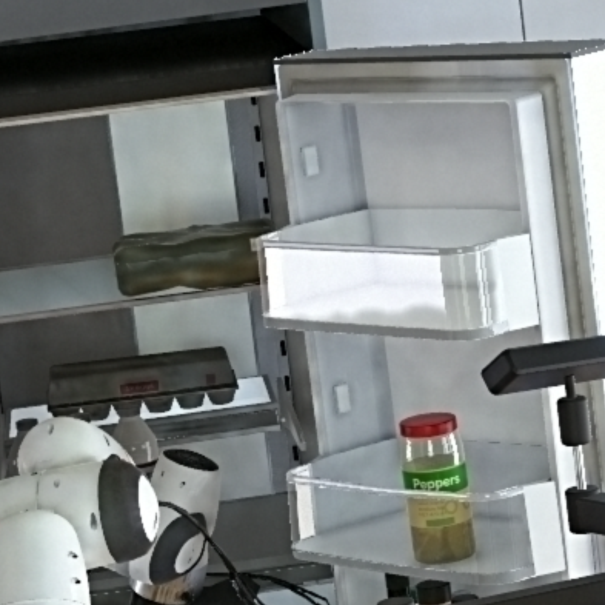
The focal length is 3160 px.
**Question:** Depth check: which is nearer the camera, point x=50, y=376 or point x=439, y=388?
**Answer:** Point x=439, y=388

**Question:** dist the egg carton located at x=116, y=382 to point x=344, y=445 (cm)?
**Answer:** About 58cm

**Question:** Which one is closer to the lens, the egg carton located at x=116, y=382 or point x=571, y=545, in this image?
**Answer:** Point x=571, y=545

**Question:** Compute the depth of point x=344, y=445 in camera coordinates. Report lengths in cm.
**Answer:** About 364cm

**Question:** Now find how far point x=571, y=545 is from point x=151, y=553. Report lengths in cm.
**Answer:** About 51cm

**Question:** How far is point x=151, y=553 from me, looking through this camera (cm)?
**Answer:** About 360cm

